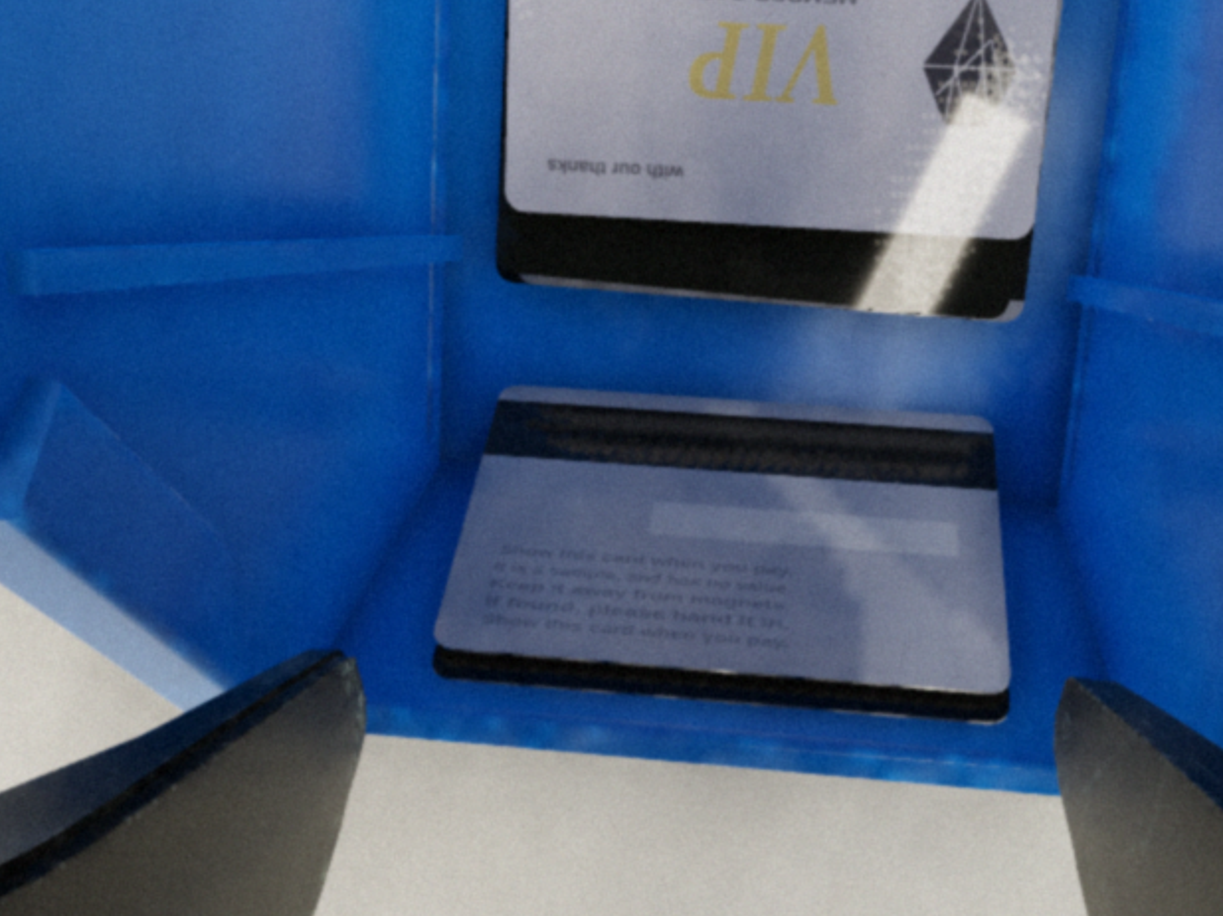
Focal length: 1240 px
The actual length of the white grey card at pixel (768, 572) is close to 0.085 m.
